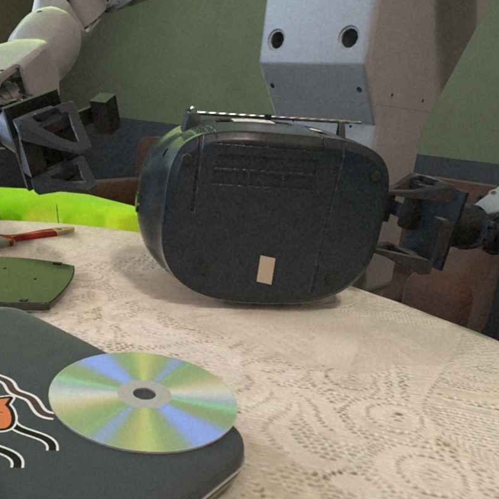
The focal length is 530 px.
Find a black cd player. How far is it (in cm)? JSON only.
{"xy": [193, 216], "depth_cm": 54.2}
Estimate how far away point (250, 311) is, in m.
0.591
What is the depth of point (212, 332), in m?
0.528
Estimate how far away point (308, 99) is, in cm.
80.0
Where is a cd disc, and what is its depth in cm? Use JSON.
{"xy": [79, 402], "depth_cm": 31.9}
